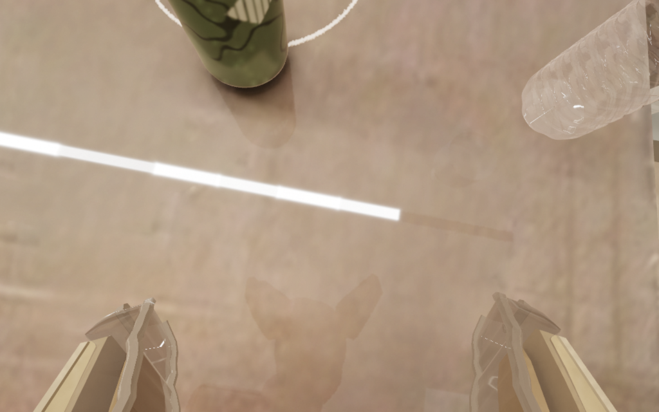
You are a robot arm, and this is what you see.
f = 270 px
The point at (255, 71) is positioned to the gripper's left.
To line the gripper up with the point at (17, 26), it needs to move 24 centimeters to the left.
Aligning the TCP with the point at (584, 354) requires a shift to the right.
Relative to the camera, the point at (255, 71) sits at a depth of 19 centimeters.
